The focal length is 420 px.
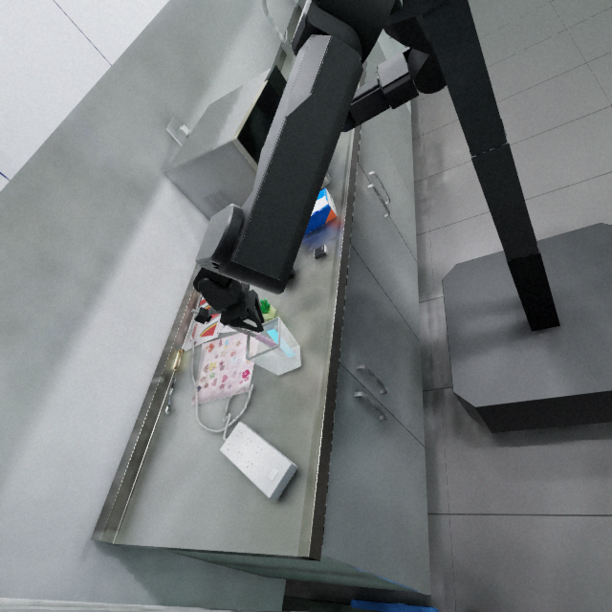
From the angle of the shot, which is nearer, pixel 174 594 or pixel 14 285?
pixel 14 285

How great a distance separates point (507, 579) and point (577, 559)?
0.196m

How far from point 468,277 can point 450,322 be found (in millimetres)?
203

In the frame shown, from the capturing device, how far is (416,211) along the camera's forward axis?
7.722 ft

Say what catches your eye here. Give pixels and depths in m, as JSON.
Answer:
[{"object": "pink sticker sheet", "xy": [227, 357], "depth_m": 1.198}, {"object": "cabinet door", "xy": [397, 262], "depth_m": 1.686}, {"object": "white power strip", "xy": [273, 483], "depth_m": 0.839}]

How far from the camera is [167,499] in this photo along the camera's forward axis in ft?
3.308

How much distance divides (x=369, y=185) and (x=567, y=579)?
1.360m

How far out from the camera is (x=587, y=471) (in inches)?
49.71

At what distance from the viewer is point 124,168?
54.26 inches

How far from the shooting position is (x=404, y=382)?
1431 millimetres

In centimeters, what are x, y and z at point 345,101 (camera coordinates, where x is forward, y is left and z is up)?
(56.9, -5.3, 27.5)

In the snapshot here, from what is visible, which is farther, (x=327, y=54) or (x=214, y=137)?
(x=214, y=137)

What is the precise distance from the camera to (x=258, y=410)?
1.015 meters

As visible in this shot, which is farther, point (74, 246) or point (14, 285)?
point (74, 246)

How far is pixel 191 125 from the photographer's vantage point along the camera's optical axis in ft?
5.669

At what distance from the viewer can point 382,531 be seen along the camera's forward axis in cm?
104.2

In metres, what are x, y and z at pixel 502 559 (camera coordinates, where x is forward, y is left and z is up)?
(1.252, -0.582, -0.752)

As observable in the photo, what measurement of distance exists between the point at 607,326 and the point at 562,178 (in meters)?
1.011
